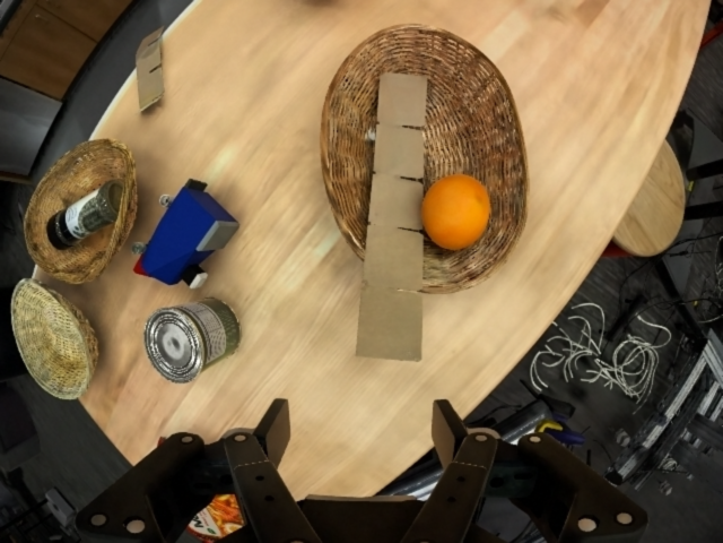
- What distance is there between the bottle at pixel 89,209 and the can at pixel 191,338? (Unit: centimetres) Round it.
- 21 cm
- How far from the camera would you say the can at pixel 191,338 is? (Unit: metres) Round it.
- 0.24 m
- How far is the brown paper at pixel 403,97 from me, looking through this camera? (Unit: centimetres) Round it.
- 27 cm
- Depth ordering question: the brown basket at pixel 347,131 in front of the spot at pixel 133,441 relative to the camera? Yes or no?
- yes
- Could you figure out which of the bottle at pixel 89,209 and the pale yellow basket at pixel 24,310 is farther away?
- the pale yellow basket
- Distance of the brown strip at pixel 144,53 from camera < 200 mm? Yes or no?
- no
